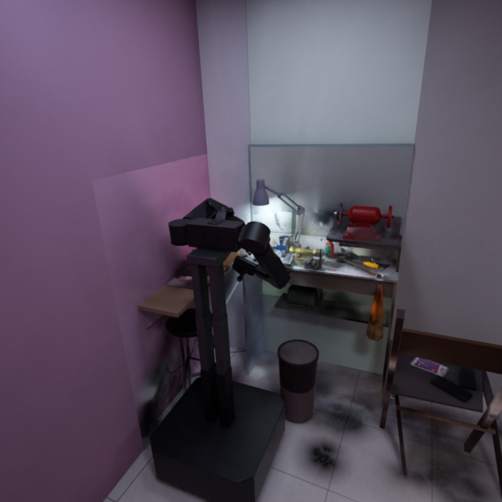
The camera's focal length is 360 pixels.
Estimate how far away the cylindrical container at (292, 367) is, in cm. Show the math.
Physical size: about 51.9 cm
Edges: (291, 422), (299, 339)
Size in pixels = sqrt((299 - 291)^2 + (422 - 339)^2) = 83 px
Distance from the camera = focal length * physical size / size in pixels = 360 * 51.9 / 83 = 225.1 cm
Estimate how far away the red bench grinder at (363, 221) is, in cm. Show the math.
Physical size: about 20.4 cm
Edges: (362, 239), (364, 205)
Size in pixels = sqrt((364 - 362)^2 + (239 - 205)^2) = 34 px
Distance from the camera = focal length * physical size / size in pixels = 360 * 20.4 / 34 = 216.0 cm
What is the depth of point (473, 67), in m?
1.823
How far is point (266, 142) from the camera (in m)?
2.351
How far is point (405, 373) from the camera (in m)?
1.892
